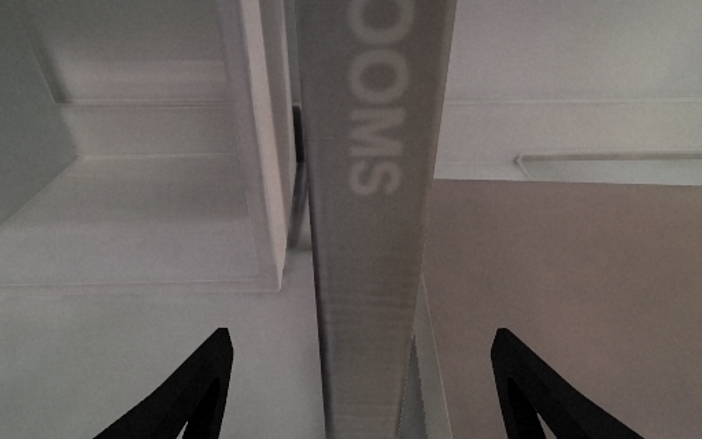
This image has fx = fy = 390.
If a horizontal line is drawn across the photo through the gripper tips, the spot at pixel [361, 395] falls below it.
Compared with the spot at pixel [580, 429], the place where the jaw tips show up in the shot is higher.
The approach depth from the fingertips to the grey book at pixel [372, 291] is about 21 millimetres.
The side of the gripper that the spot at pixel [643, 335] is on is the right.
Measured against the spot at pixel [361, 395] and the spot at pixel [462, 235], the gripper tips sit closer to the spot at pixel [361, 395].
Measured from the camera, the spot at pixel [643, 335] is 202 millimetres away.
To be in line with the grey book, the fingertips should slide 4 millimetres to the right.
